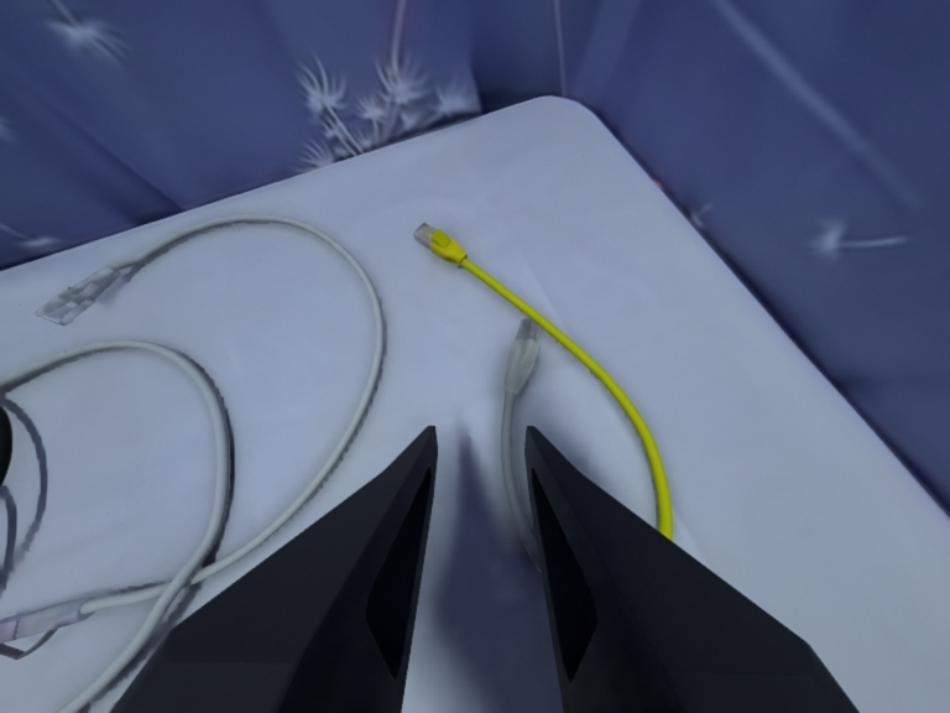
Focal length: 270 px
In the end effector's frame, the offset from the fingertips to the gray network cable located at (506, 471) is 1.3 centimetres right, 3.5 centimetres down and 1.3 centimetres forward.
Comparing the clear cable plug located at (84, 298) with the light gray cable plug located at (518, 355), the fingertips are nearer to the light gray cable plug.
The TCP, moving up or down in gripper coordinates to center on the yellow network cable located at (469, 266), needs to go 4.6 centimetres up.
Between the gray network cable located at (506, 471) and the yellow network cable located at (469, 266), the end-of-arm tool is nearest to the gray network cable.
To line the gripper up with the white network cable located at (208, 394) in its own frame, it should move 15.3 centimetres left and 1.3 centimetres down.
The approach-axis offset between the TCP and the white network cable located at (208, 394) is 4.4 centimetres.
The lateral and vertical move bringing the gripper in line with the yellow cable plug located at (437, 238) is 2.8 centimetres left and 6.3 centimetres up.
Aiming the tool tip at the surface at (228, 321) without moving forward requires 16.0 centimetres left and 1.7 centimetres up.
